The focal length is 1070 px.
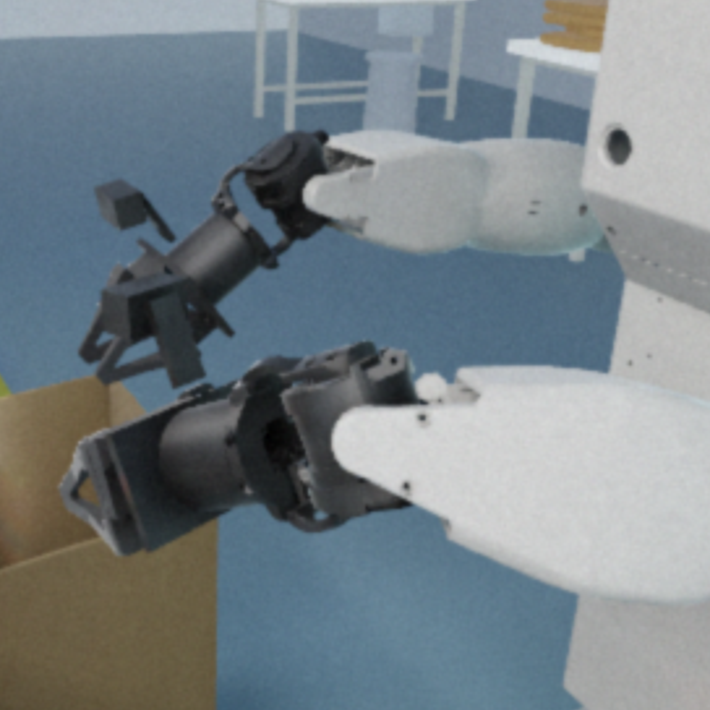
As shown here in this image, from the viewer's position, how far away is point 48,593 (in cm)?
117.6

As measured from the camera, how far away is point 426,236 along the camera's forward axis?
0.897 metres

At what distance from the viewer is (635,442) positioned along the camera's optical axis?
45.5 centimetres

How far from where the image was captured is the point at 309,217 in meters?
0.849

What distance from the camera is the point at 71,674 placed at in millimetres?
1232

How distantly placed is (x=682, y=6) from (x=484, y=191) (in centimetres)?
26.5

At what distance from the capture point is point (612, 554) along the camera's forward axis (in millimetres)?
458

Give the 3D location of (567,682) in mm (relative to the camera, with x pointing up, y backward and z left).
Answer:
(-294, -978, -187)

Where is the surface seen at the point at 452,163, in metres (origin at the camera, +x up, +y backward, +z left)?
(0.155, -0.888, -0.077)

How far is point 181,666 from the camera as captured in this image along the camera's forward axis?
51.91 inches

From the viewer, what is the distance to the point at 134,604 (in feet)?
4.089

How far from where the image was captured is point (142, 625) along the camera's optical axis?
1263 mm

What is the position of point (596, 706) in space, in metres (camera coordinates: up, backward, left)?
(-0.305, -0.950, -0.206)
